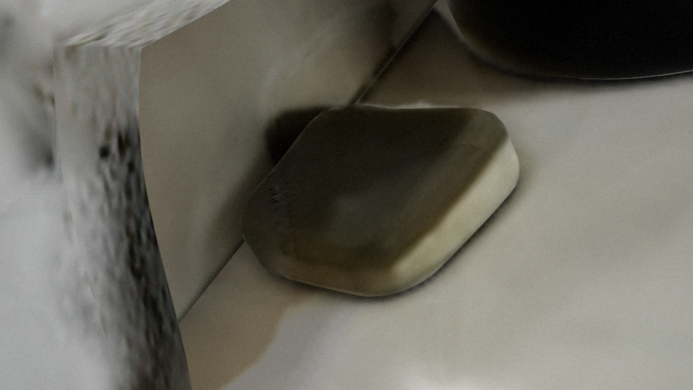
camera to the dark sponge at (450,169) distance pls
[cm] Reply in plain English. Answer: Depth: 19.7 centimeters.
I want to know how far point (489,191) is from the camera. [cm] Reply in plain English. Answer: That's 20.1 centimeters.
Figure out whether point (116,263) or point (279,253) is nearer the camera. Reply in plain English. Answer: It's point (116,263).
